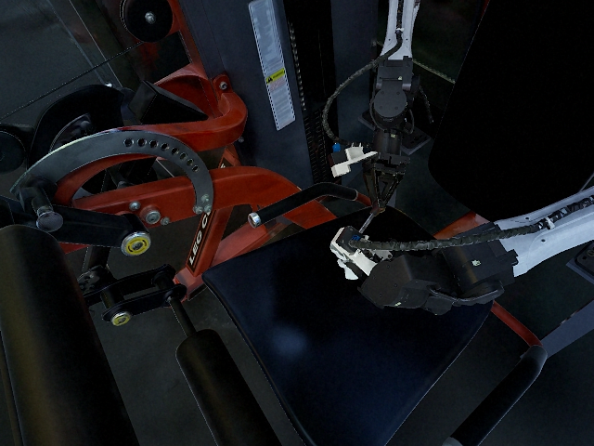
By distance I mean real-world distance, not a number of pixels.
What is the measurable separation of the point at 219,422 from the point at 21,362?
1.919 feet

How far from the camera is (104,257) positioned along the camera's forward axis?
1.059 meters

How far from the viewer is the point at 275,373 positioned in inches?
26.09

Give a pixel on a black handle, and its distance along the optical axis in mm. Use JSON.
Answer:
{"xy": [316, 190], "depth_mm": 949}

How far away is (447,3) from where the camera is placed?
1382 millimetres

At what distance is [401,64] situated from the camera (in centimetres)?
71.9

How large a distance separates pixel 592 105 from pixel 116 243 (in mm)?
872

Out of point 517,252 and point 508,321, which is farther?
point 508,321

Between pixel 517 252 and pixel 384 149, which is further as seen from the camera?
pixel 384 149

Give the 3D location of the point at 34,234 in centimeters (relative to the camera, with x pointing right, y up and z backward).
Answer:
(-34.8, -1.5, -49.1)

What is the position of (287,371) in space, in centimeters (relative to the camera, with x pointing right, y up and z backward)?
(-1.8, -26.6, -66.4)

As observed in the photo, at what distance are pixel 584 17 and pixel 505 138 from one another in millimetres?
220

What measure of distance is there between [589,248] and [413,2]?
62.5 cm

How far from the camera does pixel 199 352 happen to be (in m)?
0.943

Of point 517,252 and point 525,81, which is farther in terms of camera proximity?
point 525,81

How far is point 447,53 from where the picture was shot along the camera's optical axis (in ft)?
4.940

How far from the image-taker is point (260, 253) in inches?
33.26

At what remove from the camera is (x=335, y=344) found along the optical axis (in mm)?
697
